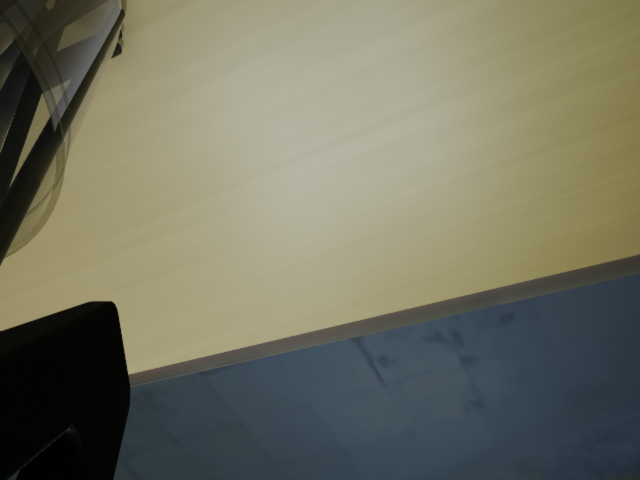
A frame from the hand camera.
what is distance of the spot at pixel (58, 373) to the camera
(in meters)
0.055 metres
How far away does the spot at pixel (93, 309) sit from the point where this was shot? (in meters)
0.064 metres
Farther one, the black straw near (11, 218) or the spot at pixel (107, 368)?
the black straw near (11, 218)
When you look at this photo, can you tell me which of the two, the spot at pixel (25, 118) or the spot at pixel (101, 364), is positioned farther away from the camera that took it?
the spot at pixel (25, 118)
Please compare the spot at pixel (91, 316) and the spot at pixel (79, 99) and say which is nearer to the camera.
the spot at pixel (91, 316)
Measure the straight-line distance from the spot at pixel (58, 373) to the black straw near (11, 218). (in meters)
0.096 metres
